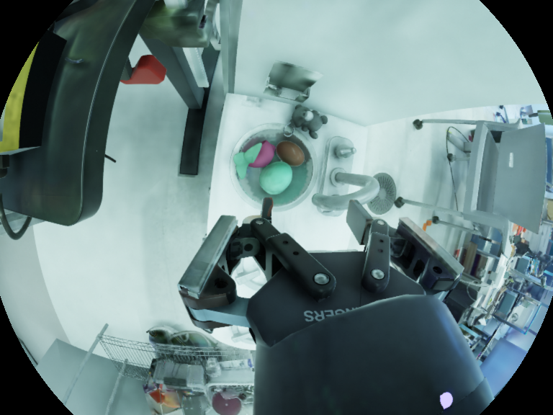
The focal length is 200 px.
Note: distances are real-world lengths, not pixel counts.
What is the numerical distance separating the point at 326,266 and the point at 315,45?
0.661 feet

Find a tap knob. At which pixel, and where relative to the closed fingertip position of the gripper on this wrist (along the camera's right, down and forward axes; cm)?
[344, 152], offset (8.7, -9.2, 14.6)

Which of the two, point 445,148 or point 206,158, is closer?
point 206,158

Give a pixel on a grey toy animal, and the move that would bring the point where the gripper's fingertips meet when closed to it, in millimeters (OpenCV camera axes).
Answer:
(315, 122), offset (40, -149, 155)

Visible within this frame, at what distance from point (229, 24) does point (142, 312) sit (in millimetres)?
1174

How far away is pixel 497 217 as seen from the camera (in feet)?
1.358

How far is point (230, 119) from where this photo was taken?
0.320 meters

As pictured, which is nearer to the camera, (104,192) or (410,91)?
(410,91)

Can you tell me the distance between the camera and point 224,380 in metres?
0.679

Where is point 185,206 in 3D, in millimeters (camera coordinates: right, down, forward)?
(-367, -4, 749)

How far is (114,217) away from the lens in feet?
2.227

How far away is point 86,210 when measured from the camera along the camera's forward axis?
0.073 metres

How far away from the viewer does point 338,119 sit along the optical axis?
362mm

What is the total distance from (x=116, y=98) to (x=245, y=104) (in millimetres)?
753

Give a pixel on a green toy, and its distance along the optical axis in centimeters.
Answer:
(274, 179), 35.1 centimeters

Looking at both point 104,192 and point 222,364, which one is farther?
point 222,364

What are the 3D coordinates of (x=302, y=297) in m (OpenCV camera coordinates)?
(0.010, 0.035, 0.072)

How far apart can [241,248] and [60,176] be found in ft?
0.384

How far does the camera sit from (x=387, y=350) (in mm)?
29

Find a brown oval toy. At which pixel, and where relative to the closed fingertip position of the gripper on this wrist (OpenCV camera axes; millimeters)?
(290, 154), offset (-3, -96, 188)

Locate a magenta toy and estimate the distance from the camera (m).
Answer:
(251, 157), 0.336 m

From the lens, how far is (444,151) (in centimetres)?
103.0
